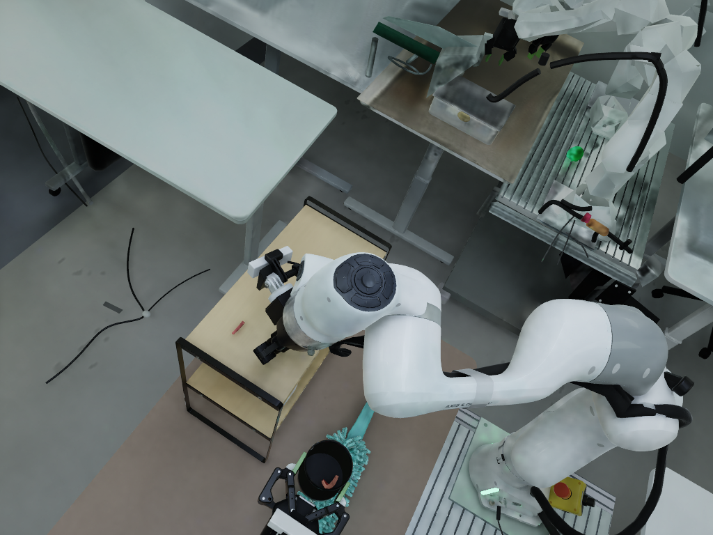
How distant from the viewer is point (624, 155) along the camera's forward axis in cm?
160.5

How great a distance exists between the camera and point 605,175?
1750mm

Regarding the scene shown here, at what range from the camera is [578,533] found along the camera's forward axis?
102.4 centimetres

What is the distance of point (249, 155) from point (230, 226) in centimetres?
91.9

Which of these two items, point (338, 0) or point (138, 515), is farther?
point (338, 0)

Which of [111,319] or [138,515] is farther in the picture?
[111,319]

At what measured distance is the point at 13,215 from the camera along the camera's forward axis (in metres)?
2.288

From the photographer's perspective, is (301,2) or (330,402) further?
(301,2)

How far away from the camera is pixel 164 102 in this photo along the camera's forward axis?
1.684m

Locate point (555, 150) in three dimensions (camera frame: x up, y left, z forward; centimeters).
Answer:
(47.7, -80.8, 214.5)

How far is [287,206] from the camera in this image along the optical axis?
2.643 m

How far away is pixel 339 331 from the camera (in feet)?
2.027

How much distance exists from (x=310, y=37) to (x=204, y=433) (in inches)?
65.19

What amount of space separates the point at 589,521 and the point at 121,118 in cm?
173.2

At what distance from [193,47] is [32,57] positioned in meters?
0.504

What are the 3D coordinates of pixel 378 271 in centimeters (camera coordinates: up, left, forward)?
(-0.4, -2.4, 59.0)

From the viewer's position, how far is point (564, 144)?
217.9 cm
